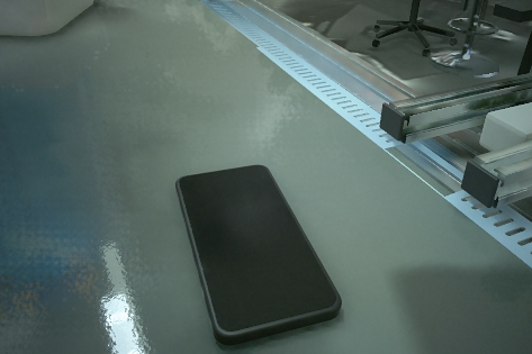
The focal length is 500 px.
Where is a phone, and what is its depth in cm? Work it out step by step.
Pixel: (259, 264)
Opposite edges: (194, 264), (305, 235)
Apparent size = √((305 − 194)² + (264 − 235)²) = 115 px
Actual size ≈ 7.5 cm
Depth = focal length × actual size ÷ apparent size = 500 × 7.5 ÷ 115 = 32.6 cm
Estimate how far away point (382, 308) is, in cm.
29.7
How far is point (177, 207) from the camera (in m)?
0.37
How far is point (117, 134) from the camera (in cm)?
46.6
